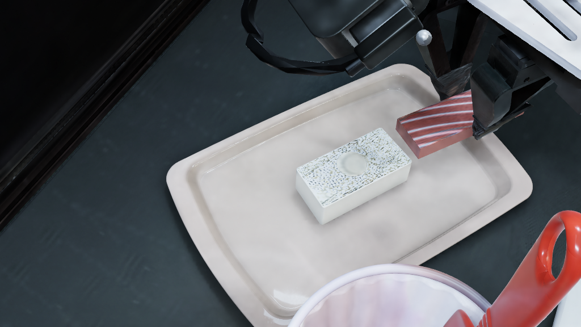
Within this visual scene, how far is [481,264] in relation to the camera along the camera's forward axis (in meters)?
0.42

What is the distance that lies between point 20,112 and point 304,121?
198mm

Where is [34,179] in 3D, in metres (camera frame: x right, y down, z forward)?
(-0.176, 0.011, 0.448)

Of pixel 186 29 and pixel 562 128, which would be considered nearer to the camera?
pixel 562 128

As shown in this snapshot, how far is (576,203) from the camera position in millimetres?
455

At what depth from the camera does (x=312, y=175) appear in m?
0.43

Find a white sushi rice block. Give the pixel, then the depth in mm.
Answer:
(379, 161), 439 mm

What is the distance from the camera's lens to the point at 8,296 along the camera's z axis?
401 millimetres

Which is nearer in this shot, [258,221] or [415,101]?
[258,221]

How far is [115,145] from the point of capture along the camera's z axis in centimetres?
47.5

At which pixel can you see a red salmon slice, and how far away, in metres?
(431,126), 0.376 metres

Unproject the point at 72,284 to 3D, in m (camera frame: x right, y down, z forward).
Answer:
(-0.136, 0.076, 0.407)

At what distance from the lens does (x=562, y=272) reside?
0.20 metres

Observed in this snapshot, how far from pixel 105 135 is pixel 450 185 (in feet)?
0.82

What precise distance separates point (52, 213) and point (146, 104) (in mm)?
112

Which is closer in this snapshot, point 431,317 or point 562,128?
point 431,317

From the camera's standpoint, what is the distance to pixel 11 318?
15.44 inches

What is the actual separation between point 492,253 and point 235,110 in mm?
212

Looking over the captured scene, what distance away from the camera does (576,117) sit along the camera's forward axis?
0.50 m
